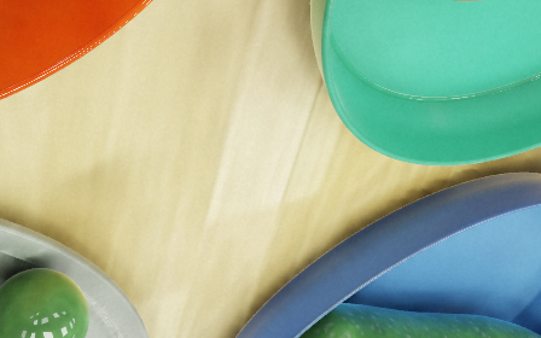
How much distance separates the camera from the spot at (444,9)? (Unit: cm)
32.8
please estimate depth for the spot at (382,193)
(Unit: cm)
39.5
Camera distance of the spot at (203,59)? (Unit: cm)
29.8
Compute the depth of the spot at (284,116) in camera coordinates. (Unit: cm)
33.4
